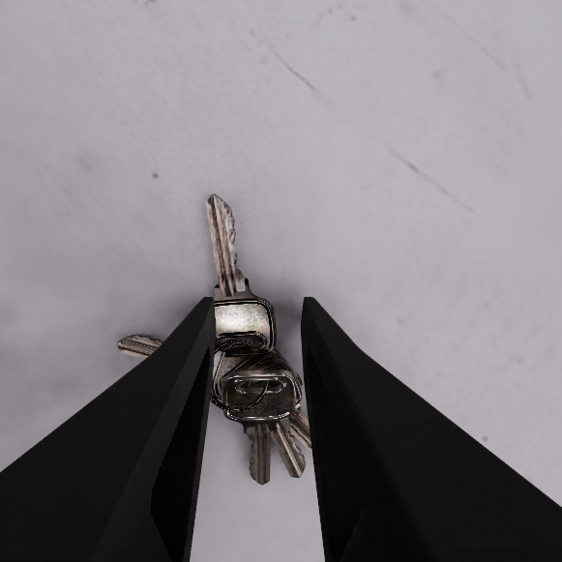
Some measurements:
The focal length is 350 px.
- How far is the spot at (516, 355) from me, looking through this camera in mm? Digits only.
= 131
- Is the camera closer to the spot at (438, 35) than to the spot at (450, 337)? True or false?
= True.
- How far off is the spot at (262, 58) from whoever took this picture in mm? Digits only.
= 92
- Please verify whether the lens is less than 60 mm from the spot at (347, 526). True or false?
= False.
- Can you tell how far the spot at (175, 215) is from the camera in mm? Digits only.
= 104
